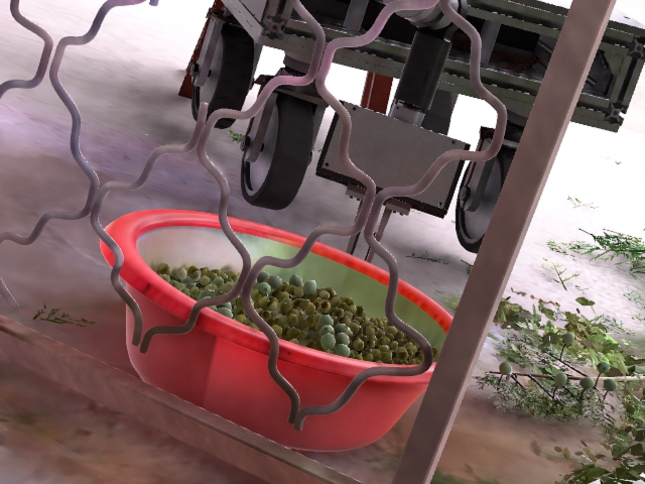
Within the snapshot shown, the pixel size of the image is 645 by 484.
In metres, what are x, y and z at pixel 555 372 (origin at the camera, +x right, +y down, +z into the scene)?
(0.269, 0.151, 2.161)

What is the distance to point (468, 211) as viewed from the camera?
2.555 metres

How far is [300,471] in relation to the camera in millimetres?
1647

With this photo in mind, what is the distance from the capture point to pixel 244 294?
1630mm

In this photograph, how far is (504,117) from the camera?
1494 millimetres

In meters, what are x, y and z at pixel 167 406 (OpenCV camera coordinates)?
(-0.139, 0.148, 1.684)

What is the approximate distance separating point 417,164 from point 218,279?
11.40 inches

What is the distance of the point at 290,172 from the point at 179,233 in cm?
44.3

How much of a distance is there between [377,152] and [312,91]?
0.347 metres

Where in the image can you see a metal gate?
[93, 202]

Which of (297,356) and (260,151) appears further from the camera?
(260,151)

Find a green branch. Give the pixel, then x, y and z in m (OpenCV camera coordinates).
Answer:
(518, 357), at (0.230, 0.135, 2.197)

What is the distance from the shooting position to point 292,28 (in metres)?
2.278

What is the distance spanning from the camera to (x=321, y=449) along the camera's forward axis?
1.756 metres

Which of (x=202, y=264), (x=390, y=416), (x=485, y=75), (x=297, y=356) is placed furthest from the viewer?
(x=485, y=75)

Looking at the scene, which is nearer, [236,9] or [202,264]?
[202,264]

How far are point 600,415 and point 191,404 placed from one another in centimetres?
56.4

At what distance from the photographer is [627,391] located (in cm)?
214.5

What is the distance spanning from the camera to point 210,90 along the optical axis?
270.9cm
